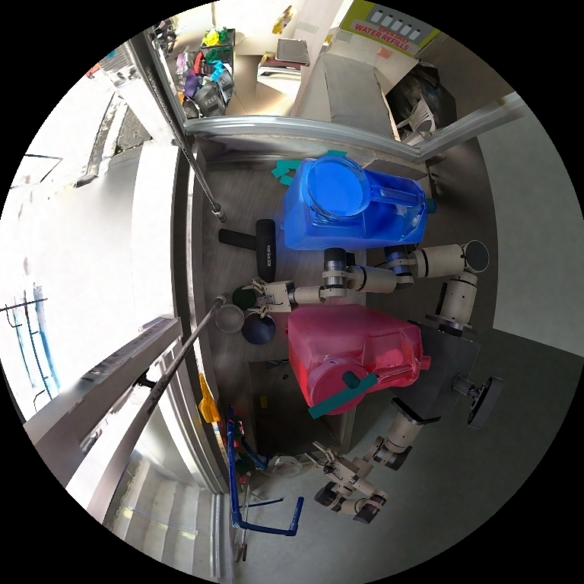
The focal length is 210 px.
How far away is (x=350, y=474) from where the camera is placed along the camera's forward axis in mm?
465

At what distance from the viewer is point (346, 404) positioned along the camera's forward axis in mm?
356

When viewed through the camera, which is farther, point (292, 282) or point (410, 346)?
point (292, 282)

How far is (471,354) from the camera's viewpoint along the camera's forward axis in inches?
19.34

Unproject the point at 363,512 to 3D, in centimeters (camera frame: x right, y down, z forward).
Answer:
(21.5, 65.9, 33.8)

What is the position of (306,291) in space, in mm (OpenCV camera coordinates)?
(38, -1, 524)

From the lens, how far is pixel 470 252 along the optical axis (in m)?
0.50

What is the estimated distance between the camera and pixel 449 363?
18.74 inches

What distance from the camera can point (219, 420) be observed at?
1.936 ft

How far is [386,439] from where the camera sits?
62.5 centimetres

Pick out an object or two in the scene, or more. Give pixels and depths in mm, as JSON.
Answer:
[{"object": "pink jerrycan", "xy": [381, 333], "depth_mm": 431}, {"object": "blue pipe", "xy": [233, 484], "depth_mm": 362}, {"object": "orange-yellow utensil", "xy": [211, 406], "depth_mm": 579}, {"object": "blue jerrycan", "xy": [389, 204], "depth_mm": 365}, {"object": "teal flat strip", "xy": [369, 379], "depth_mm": 353}]

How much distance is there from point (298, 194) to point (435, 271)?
0.47 metres

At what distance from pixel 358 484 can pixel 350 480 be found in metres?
0.03

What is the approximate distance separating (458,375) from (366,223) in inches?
22.40

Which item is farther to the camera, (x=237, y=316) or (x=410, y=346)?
(x=237, y=316)

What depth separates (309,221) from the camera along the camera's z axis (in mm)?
341

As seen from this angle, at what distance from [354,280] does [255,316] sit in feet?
1.18

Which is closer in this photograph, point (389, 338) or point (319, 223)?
point (319, 223)
